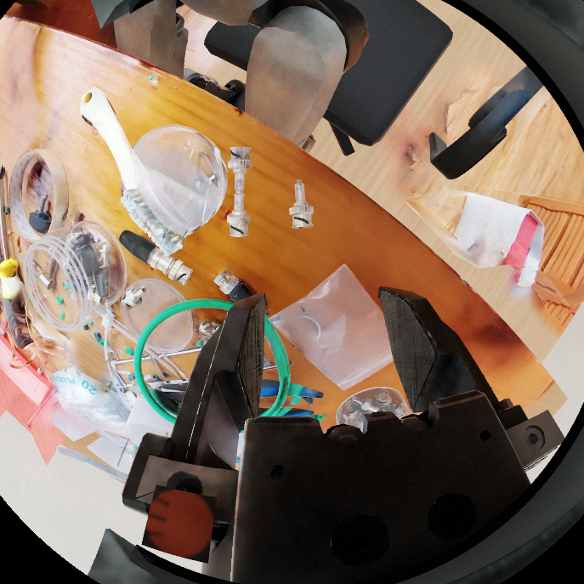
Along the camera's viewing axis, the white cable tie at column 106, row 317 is 177 mm out.
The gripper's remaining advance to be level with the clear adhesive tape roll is 58 mm.
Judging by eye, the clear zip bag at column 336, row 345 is 198 mm from the camera.
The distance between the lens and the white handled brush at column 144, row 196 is 128 mm.
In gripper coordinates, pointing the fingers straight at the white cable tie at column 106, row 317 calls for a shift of 173 mm to the left and 64 mm down.
